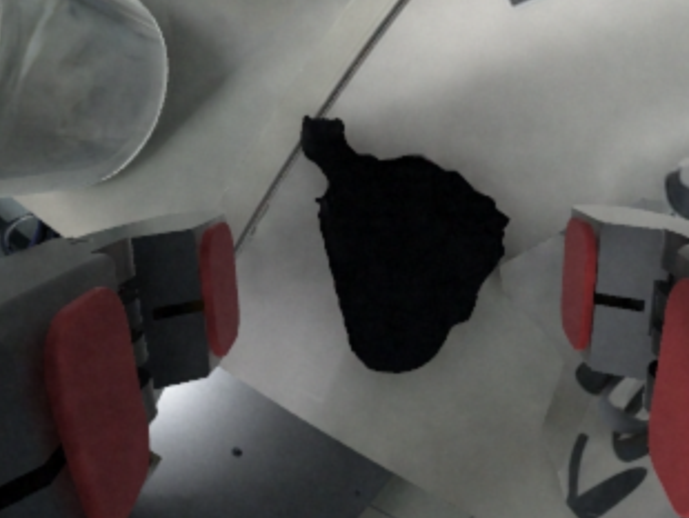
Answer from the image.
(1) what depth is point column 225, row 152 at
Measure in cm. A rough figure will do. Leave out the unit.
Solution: 21
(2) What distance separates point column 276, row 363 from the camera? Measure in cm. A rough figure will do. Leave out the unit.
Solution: 21
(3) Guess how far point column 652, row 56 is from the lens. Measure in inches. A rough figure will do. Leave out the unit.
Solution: 7
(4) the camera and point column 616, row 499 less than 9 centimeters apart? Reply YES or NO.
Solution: NO
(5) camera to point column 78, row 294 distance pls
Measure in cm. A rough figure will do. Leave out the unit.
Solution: 7
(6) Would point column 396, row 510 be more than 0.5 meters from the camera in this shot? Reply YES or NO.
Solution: YES
